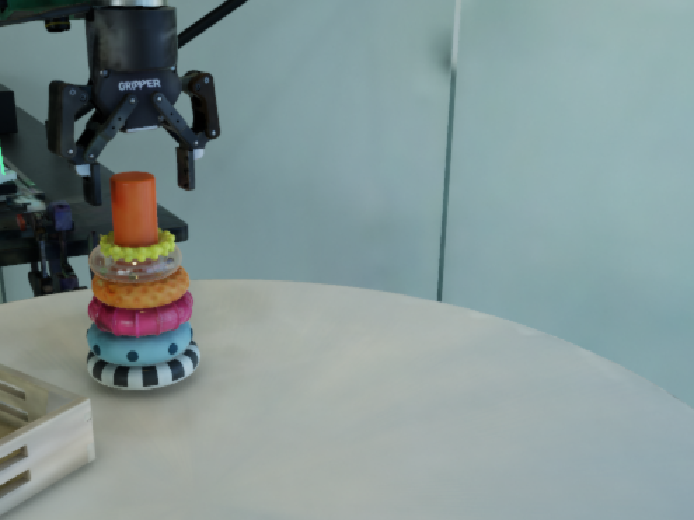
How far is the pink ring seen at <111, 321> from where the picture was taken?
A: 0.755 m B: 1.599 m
A

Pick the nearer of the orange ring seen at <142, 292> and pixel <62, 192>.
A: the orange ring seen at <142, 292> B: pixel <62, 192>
A

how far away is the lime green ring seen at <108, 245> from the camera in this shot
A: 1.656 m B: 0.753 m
B

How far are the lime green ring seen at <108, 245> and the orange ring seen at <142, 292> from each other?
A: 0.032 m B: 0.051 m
B

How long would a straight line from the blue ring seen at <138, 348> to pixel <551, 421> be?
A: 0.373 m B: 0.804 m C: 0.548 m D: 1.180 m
A

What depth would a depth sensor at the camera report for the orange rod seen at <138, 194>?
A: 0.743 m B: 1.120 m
A

